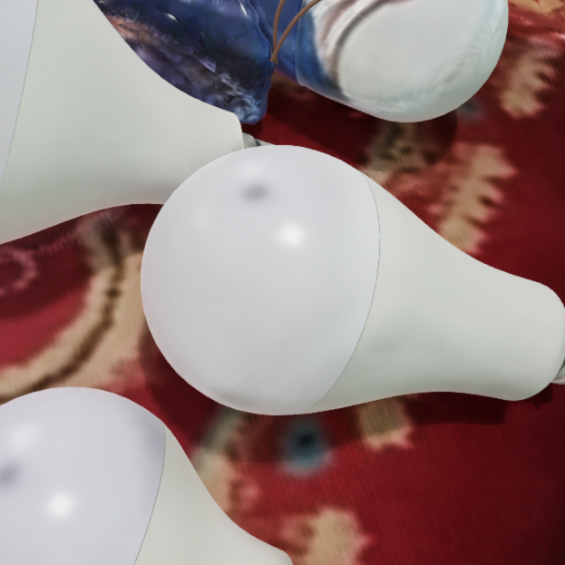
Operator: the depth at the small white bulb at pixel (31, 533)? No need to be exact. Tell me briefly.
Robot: The distance between the lens and the small white bulb at pixel (31, 533) is 10 cm.
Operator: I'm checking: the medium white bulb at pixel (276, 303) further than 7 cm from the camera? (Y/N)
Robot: Y
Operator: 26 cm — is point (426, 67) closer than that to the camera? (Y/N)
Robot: Y
